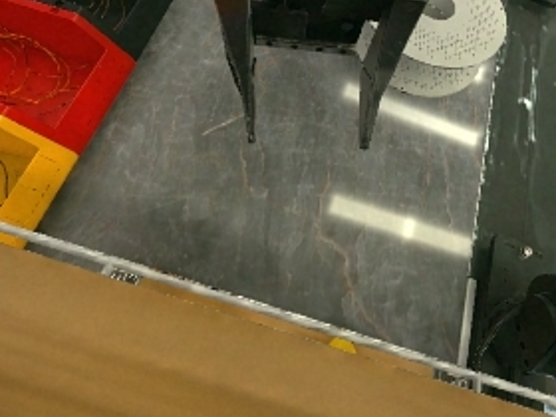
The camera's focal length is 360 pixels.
camera-to-pixel x=203, y=30 distance: 475 mm
distant one of pixel x=372, y=106, pixel x=205, y=197: pixel x=205, y=197
further back: pixel x=439, y=118 or pixel x=134, y=368: pixel x=439, y=118
pixel x=251, y=241 range from camera: 399 mm
camera-to-pixel x=334, y=251 distance: 396 mm
pixel x=334, y=251 distance from pixel x=134, y=368: 283 mm
